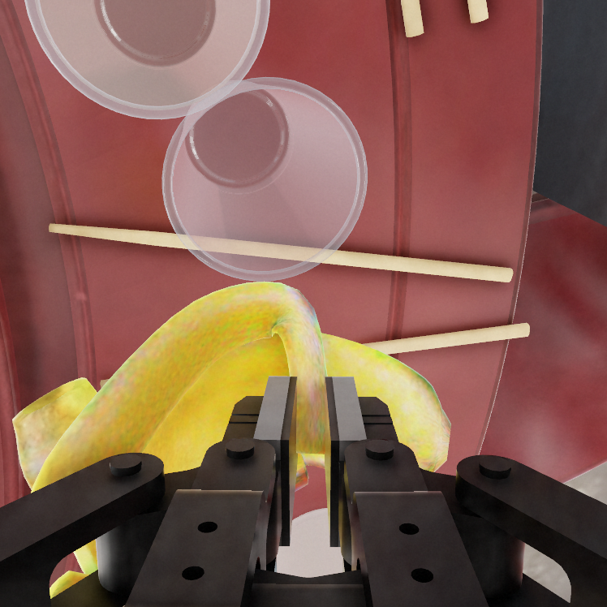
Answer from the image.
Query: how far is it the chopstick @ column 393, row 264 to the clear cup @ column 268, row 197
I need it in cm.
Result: 7.7 cm
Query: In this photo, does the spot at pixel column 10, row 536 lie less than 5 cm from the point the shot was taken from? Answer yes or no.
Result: no
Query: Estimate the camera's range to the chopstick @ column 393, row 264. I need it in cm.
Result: 32.1 cm
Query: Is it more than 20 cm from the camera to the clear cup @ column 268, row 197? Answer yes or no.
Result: yes
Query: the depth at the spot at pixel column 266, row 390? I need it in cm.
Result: 14.3 cm
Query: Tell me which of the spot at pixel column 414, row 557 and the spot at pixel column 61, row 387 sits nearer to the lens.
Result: the spot at pixel column 414, row 557
